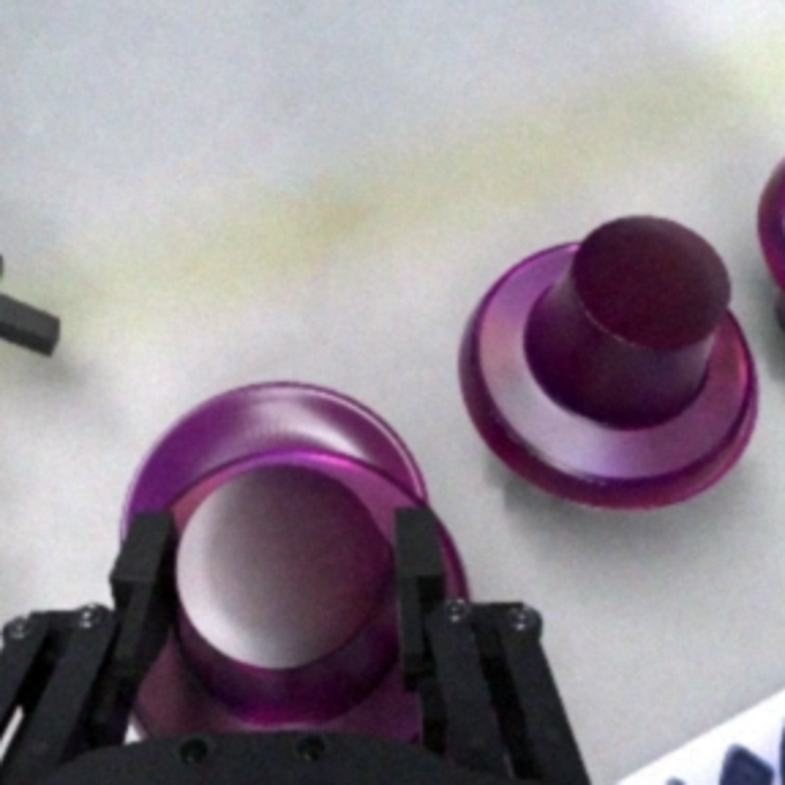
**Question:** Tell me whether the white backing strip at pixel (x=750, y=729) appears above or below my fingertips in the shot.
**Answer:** below

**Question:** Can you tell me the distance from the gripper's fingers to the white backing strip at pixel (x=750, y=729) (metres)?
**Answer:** roughly 0.160 m

